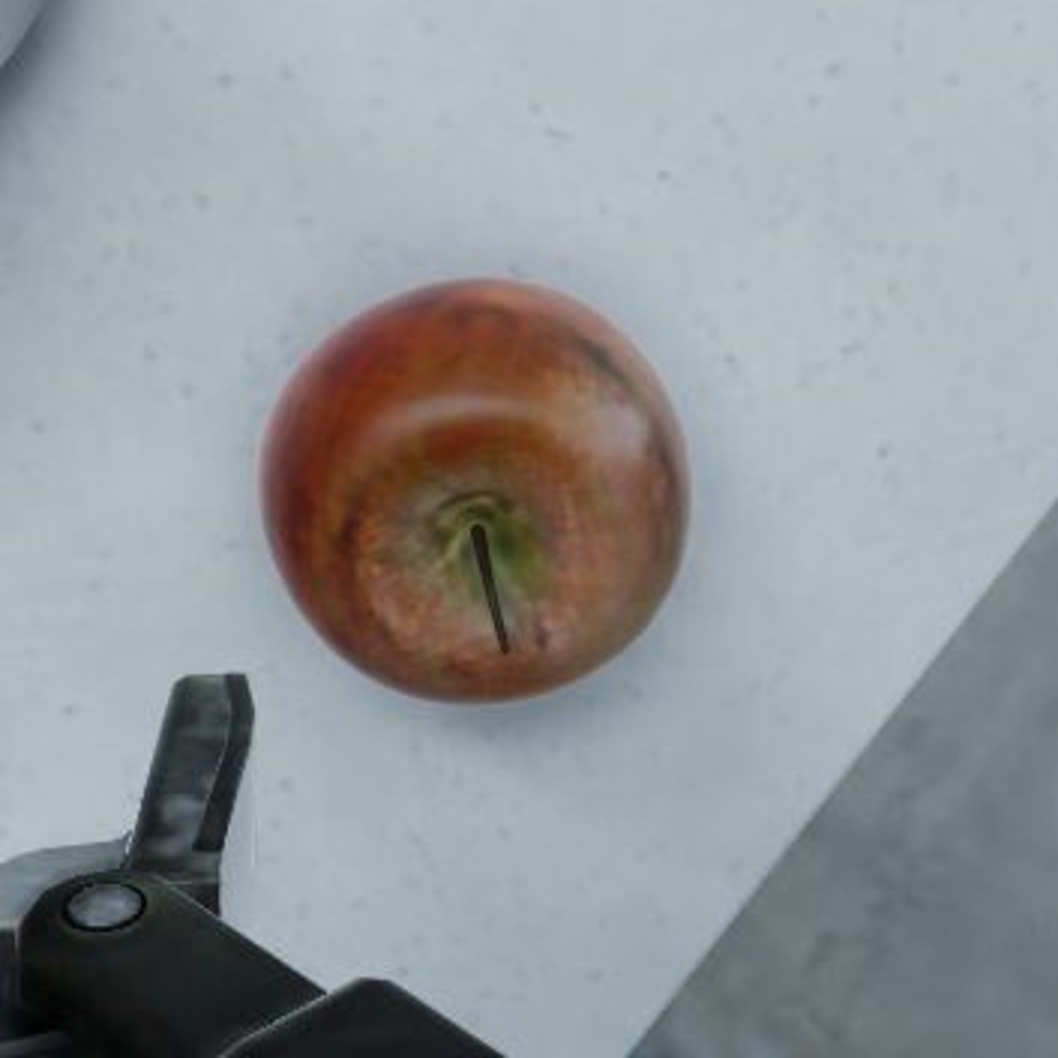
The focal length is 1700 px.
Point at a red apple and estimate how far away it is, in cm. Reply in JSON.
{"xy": [469, 427], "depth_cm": 23.4}
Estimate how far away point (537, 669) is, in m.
0.244
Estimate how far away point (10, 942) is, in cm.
11.9
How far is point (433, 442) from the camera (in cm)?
23.4
